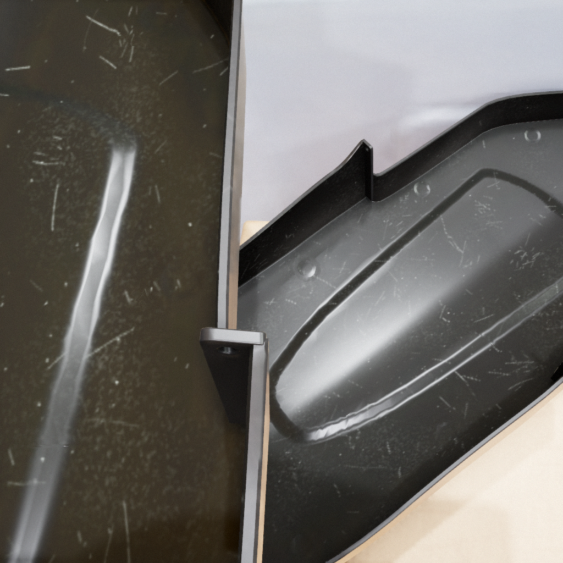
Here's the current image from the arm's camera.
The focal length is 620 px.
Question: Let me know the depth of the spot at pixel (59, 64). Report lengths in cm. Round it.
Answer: About 16cm

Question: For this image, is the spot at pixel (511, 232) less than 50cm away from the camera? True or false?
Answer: True

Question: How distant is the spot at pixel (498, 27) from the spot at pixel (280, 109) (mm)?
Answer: About 134mm

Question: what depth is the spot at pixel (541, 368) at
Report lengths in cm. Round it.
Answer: About 29cm

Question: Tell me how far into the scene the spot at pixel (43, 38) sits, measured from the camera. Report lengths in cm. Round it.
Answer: About 16cm

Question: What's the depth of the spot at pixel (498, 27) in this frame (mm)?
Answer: About 322mm

